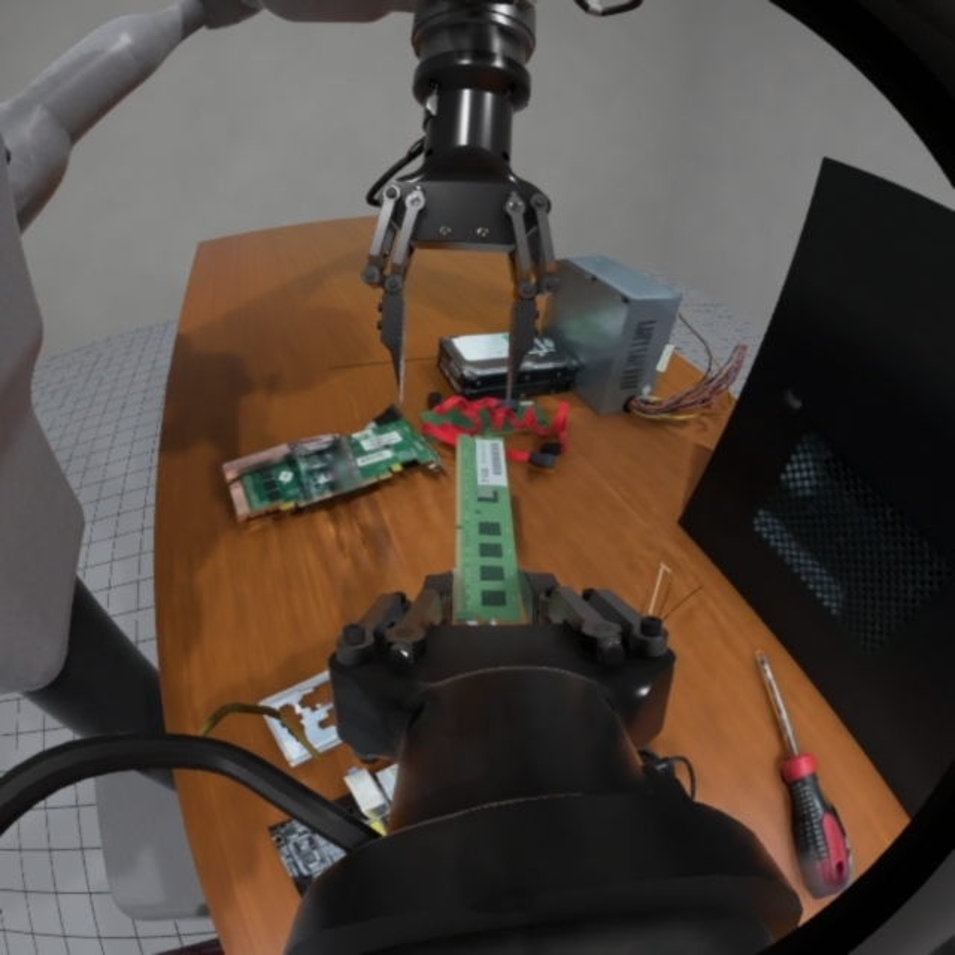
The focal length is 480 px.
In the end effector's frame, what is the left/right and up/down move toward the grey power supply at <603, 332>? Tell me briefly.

Go 5.7 in right and 7.1 in up.

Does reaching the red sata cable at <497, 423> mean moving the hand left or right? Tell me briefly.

Pretty sure it's right.

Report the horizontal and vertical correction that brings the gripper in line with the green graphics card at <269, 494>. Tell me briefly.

Translate 7.1 in left and 0.6 in up.

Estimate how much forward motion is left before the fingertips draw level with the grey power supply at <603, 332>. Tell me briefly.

Approximately 11.8 in.

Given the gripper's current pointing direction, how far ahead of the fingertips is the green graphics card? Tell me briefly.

The green graphics card: 6.4 in.

